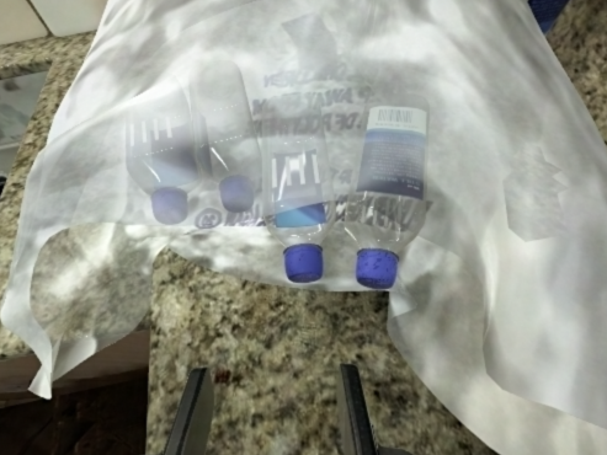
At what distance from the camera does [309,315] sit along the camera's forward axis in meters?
0.23

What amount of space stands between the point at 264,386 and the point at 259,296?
69 millimetres

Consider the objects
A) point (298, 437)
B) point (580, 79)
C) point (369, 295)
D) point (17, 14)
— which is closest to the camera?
point (298, 437)

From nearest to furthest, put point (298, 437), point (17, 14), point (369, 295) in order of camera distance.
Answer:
point (298, 437) → point (369, 295) → point (17, 14)

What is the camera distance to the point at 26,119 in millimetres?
522

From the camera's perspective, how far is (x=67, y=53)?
443 mm

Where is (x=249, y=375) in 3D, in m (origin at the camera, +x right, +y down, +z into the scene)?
(-0.044, 0.116, 0.215)

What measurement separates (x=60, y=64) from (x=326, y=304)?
56.5 centimetres

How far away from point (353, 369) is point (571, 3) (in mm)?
441

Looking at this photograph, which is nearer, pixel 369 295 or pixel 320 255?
pixel 320 255

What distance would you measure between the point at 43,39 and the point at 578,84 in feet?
2.62

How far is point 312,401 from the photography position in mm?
206

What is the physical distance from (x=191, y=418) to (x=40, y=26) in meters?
0.70

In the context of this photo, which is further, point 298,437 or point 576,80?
point 576,80

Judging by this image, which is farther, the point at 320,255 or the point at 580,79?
the point at 580,79

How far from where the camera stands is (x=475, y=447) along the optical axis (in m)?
0.19

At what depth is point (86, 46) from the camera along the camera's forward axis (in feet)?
1.48

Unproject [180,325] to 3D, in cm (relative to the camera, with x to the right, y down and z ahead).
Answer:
(-10.8, 8.5, 23.4)

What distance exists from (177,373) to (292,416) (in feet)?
0.31

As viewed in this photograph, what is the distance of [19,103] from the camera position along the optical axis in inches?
19.42

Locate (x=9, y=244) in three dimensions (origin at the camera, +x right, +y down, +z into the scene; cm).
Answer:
(-31.3, 1.8, 27.8)

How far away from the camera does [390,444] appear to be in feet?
0.64

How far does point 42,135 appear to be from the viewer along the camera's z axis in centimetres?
35.3
